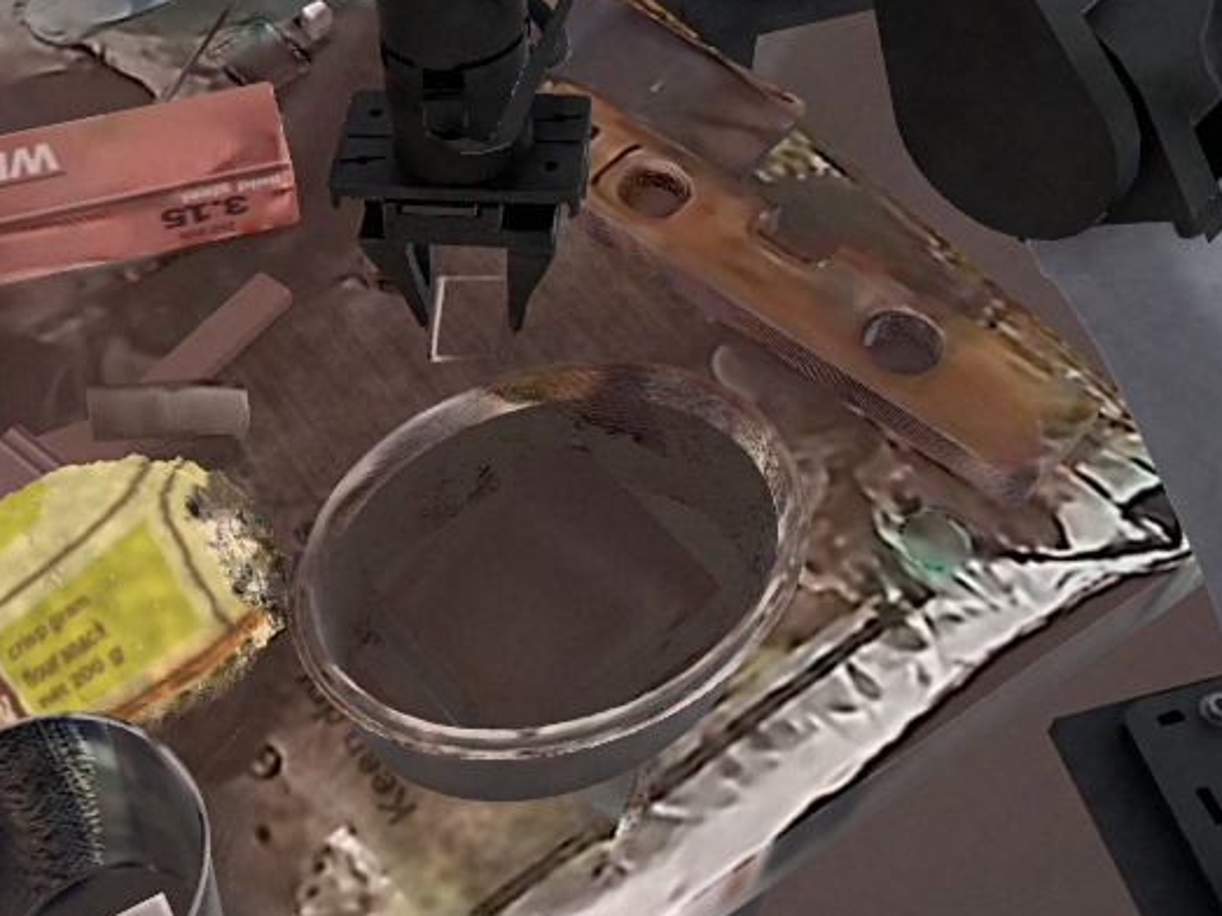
Q1. Quick one: is the round open container under 40 cm wide?
1) No 2) Yes
A1. 2

Q2. Give me the range from the camera to the yellow snack packet.
1) 48 cm 2) 33 cm 3) 70 cm 4) 22 cm
A2. 3

